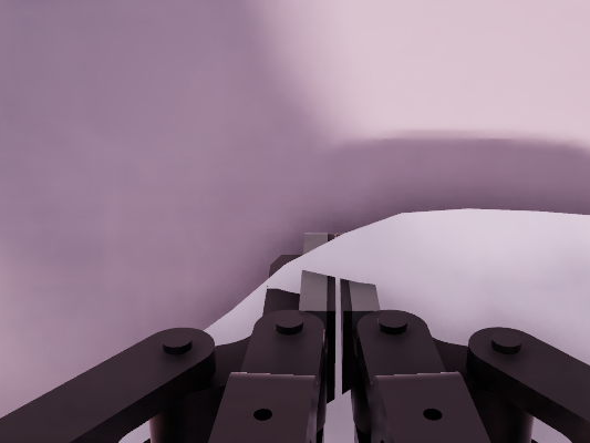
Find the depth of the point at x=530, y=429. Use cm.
Roughly 12.6 centimetres.
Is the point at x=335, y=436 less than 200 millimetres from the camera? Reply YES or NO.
YES
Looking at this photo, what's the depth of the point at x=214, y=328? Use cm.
Close to 15.7 centimetres.
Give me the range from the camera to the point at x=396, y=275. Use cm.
I'd say 14.5 centimetres.
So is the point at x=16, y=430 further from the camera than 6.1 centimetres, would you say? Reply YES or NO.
YES
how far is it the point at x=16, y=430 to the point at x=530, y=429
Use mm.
That's roughly 80 millimetres.
